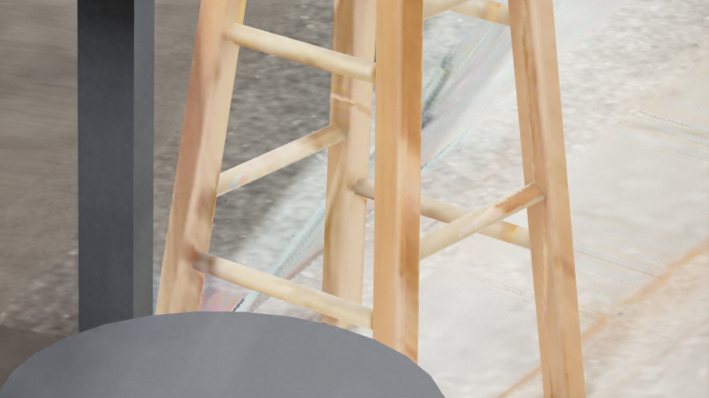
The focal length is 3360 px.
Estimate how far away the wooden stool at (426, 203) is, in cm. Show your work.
True size ≈ 37.4 cm
Edge pixels: (171, 203), (569, 203)
Size in pixels = 569 − 171 = 398 px
Depth = focal length × true size ÷ size in pixels = 3360 × 37.4 ÷ 398 = 315.7 cm
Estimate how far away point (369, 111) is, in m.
3.27
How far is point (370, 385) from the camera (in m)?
2.26
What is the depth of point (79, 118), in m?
2.51
